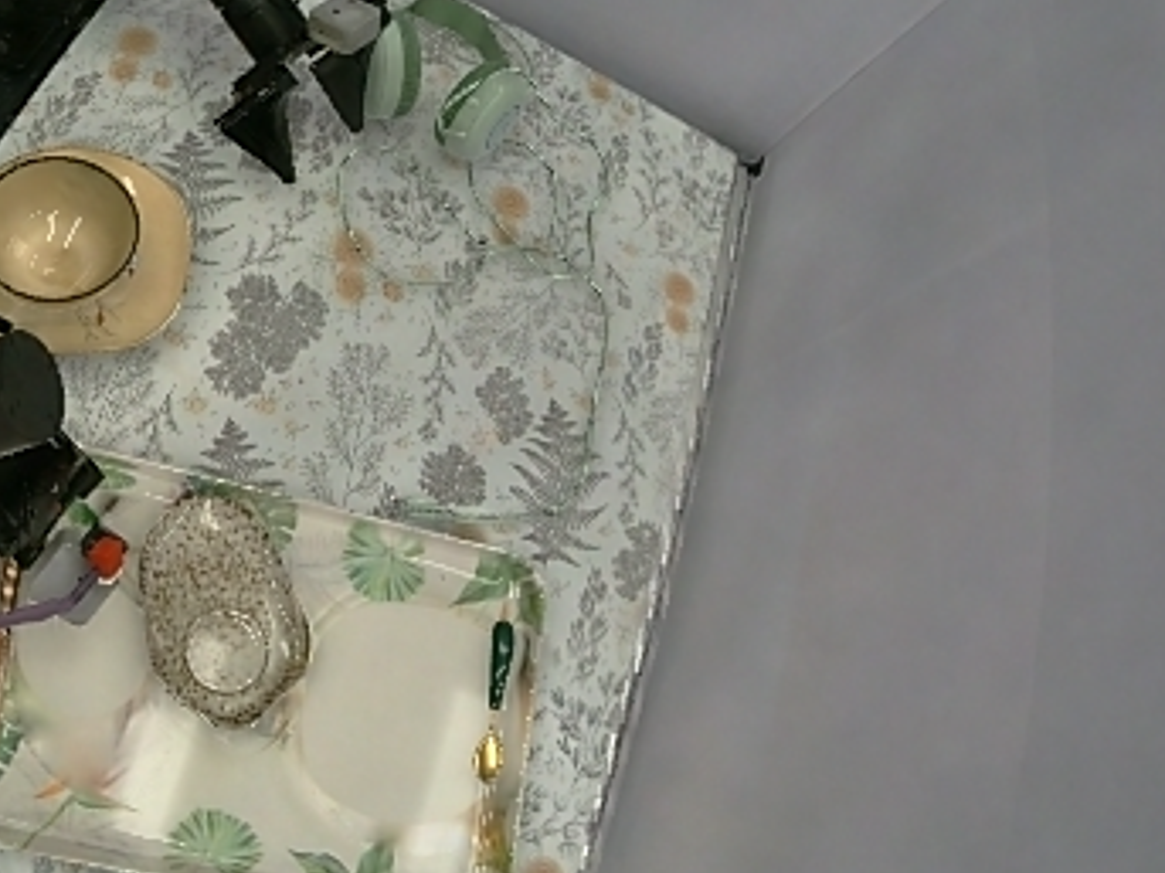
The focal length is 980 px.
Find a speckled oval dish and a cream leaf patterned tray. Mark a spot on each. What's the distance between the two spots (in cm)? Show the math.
Speckled oval dish: pixel (212, 541), depth ≈ 72.8 cm
Cream leaf patterned tray: pixel (280, 793), depth ≈ 70.7 cm
Gap across the image ≈ 19.6 cm
Depth gap = 72.8 - 70.7 = 2.1 cm
Distance = √(gap across the image² + depth gap²) = √(19.6² + 2.1²) = 19.7 cm
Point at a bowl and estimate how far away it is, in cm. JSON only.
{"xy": [45, 225], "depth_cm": 71.7}
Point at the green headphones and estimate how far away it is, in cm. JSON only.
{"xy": [480, 107], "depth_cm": 84.1}
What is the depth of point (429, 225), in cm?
89.3
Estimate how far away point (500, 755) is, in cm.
77.6
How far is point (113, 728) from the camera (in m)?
0.672
